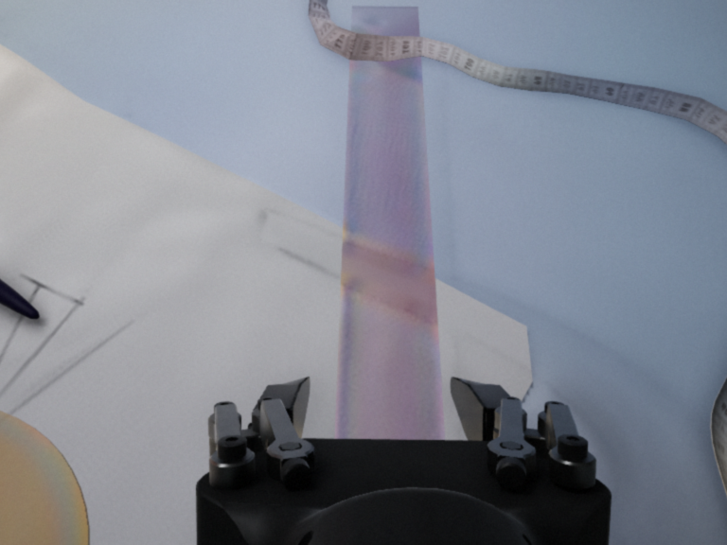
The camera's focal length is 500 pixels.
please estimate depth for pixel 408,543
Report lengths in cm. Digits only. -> 7.2
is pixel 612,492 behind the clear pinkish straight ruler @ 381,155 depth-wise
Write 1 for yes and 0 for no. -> 0
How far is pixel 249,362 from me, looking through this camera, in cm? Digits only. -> 25.6
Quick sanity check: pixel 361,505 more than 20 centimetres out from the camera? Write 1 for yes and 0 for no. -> 0
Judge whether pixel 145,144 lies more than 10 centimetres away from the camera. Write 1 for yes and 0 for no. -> 1
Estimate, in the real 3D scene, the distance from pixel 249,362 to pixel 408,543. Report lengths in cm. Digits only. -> 19.6
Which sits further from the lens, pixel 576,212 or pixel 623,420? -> pixel 576,212
